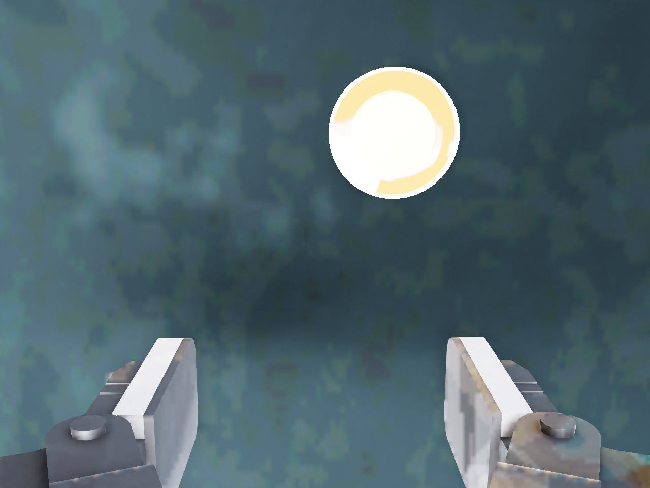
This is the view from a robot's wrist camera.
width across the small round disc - 3.0 cm.
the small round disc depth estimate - 16.7 cm.
